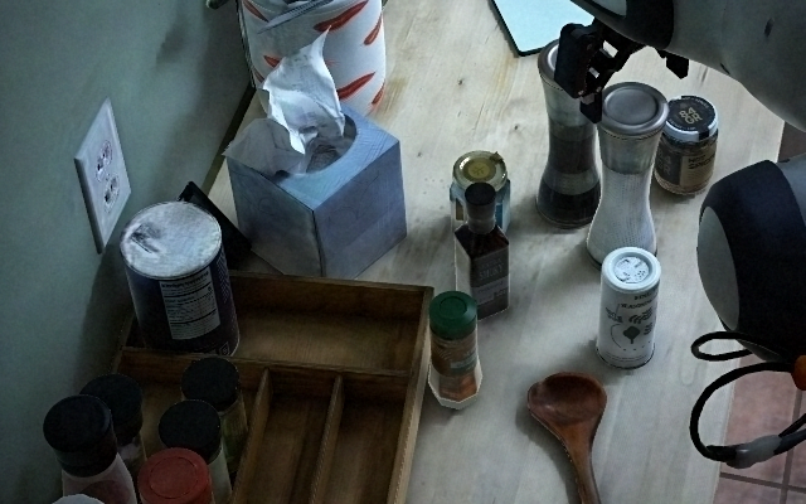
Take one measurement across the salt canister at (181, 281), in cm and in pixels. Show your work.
True size: about 8.3 cm
Endpoints: (131, 291), (227, 273)
Size in pixels = sqrt((227 - 131)^2 + (291 - 273)^2) = 98 px
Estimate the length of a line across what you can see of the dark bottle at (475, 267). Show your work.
True size: about 4.9 cm
Endpoints: (455, 267), (508, 267)
Size in pixels = 508 - 455 = 53 px
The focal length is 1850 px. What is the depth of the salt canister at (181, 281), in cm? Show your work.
Depth = focal length * true size / size in pixels = 1850 * 8.3 / 98 = 156.7 cm
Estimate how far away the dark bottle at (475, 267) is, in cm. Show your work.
Depth = focal length * true size / size in pixels = 1850 * 4.9 / 53 = 171.0 cm
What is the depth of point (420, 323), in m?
1.616
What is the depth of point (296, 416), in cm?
161.1
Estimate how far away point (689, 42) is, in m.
1.118
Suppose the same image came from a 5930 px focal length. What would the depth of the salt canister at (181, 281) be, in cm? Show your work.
Depth = focal length * true size / size in pixels = 5930 * 8.3 / 98 = 502.2 cm
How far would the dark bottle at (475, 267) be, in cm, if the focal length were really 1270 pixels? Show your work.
Depth = focal length * true size / size in pixels = 1270 * 4.9 / 53 = 117.4 cm
